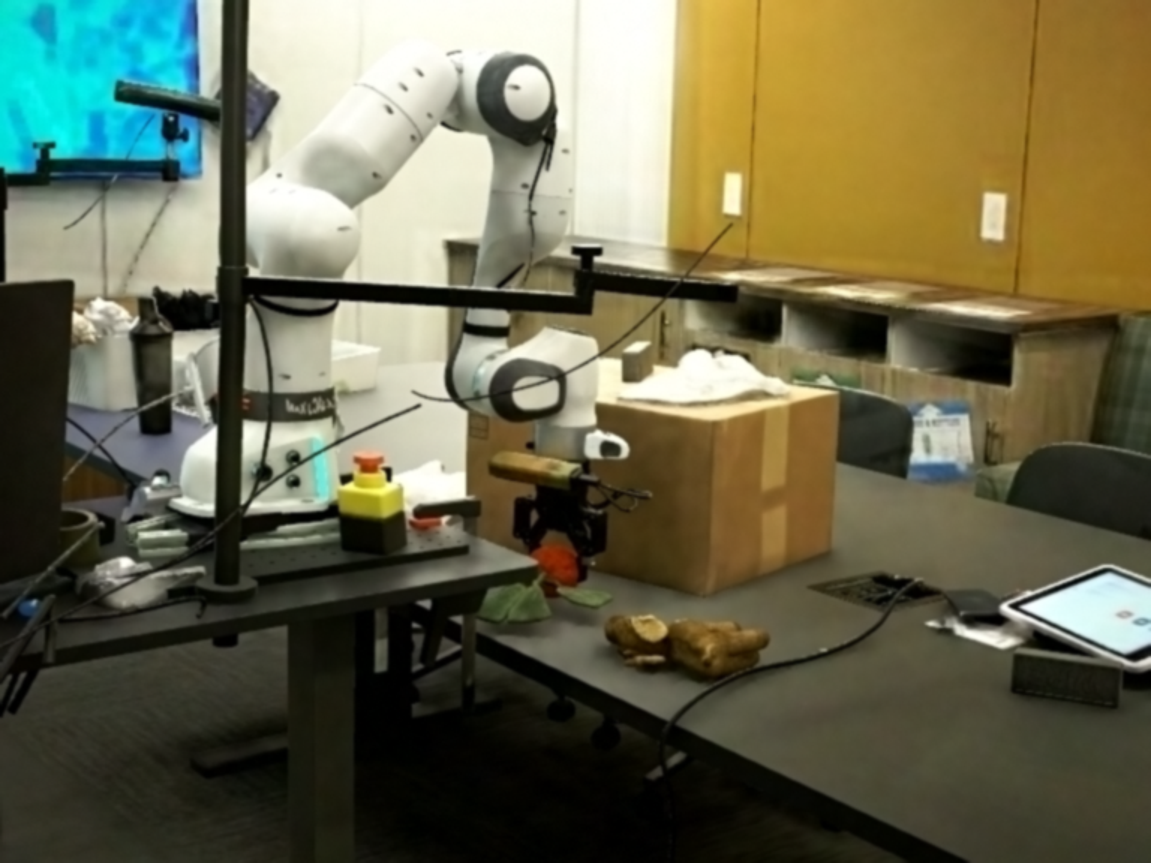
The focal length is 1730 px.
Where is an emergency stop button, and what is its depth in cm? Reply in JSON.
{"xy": [367, 508], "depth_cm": 206.3}
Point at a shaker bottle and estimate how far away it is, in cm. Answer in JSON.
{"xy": [159, 358], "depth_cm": 352.2}
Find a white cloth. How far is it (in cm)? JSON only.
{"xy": [724, 381], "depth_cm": 259.0}
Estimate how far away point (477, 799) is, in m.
3.558
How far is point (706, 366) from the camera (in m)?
2.654
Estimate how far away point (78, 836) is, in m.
3.341
